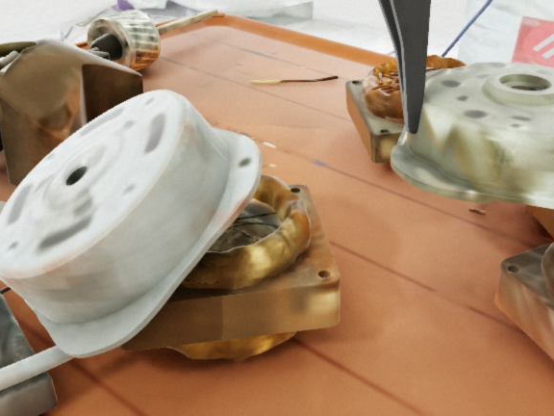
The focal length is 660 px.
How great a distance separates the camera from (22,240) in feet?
0.684

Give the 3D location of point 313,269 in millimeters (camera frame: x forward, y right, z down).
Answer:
(224, 12, 21)

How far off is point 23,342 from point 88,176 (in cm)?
6.0

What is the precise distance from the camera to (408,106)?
9.13 inches

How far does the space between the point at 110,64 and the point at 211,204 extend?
17.7 centimetres

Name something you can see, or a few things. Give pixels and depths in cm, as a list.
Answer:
- light grey motor housing (123, 182): 19.8 cm
- silver motor end housing (462, 153): 21.9 cm
- silver motor rotor (135, 50): 46.1 cm

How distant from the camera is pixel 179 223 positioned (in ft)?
0.639

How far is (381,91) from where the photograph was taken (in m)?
0.357

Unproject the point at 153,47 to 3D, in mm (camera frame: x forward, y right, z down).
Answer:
(476, -88, -115)

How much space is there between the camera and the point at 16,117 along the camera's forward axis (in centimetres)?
31.4

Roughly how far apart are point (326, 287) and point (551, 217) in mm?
129

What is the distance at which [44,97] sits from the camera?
31.8cm

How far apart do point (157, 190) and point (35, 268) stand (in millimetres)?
42

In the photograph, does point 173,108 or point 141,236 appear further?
point 173,108

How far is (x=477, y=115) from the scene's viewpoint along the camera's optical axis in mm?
219

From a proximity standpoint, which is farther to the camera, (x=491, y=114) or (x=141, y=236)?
(x=491, y=114)

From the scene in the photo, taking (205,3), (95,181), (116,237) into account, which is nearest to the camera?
(116,237)

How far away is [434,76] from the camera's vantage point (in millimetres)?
250
